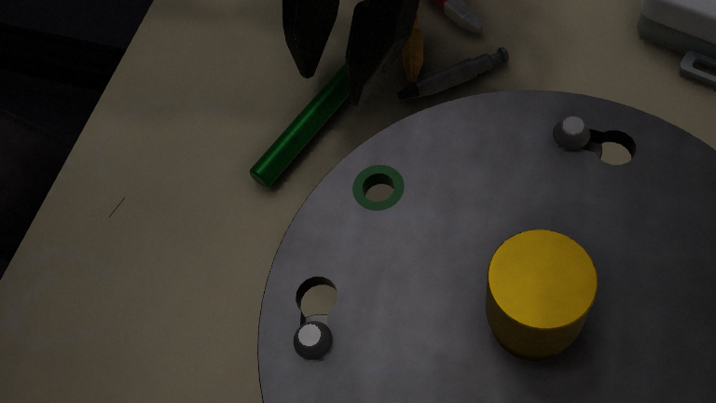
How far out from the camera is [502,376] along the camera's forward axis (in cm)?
16.7

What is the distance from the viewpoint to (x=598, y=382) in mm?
164

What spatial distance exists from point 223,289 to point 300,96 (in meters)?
0.105

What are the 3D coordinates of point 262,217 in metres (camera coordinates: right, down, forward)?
(-0.044, 0.007, 0.333)

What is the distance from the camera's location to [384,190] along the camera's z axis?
0.330 meters

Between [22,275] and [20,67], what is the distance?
1.075 m

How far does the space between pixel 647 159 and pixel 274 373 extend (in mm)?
109

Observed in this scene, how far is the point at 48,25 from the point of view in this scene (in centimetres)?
148.6

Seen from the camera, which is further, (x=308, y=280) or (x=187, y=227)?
(x=187, y=227)

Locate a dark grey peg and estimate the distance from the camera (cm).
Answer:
(448, 73), 34.3 cm

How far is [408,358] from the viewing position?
0.172m

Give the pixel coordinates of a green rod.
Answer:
(319, 113)

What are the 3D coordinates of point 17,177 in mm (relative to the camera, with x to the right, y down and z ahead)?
(-232, -16, 493)

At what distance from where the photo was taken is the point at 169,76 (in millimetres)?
379

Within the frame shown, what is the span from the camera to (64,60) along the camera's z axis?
124.0cm

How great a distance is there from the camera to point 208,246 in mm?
330

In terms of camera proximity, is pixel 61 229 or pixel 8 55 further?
pixel 8 55

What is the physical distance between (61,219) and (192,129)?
0.249 ft

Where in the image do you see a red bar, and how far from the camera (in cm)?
(450, 9), 36.3 cm

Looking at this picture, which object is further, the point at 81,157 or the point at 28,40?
the point at 28,40
